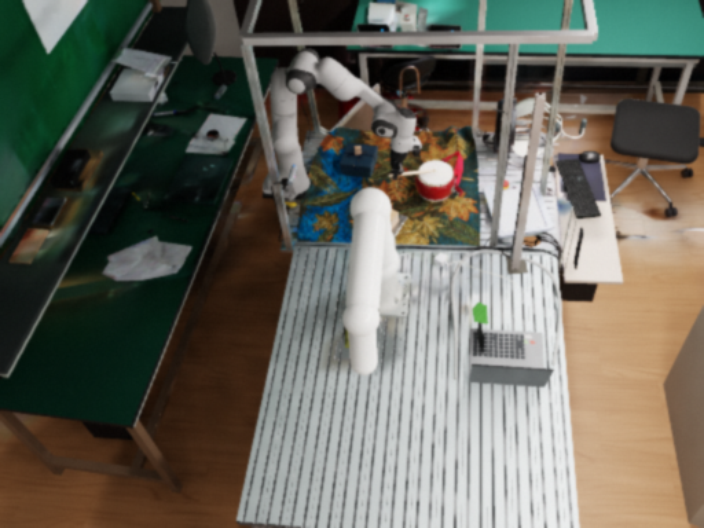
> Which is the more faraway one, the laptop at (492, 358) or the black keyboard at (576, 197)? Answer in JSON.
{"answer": "black keyboard"}
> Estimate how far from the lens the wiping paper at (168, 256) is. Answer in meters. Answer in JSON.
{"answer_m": 3.19}
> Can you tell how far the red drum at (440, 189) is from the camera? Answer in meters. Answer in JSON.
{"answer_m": 3.17}
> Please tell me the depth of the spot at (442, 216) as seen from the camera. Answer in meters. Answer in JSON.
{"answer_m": 3.18}
